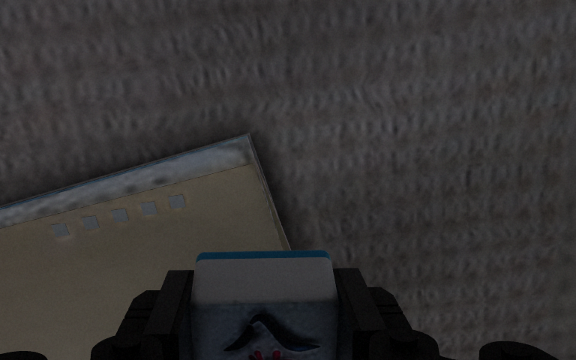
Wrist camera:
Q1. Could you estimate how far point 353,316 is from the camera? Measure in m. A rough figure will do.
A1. 0.13 m.

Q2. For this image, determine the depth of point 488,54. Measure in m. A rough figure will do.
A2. 0.19 m.

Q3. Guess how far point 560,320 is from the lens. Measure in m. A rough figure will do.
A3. 0.23 m.

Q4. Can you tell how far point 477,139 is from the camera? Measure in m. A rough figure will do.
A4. 0.20 m.

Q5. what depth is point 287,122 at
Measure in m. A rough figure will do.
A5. 0.20 m.

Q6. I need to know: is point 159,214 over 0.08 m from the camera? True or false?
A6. True.

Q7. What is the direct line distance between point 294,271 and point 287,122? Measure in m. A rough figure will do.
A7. 0.06 m.

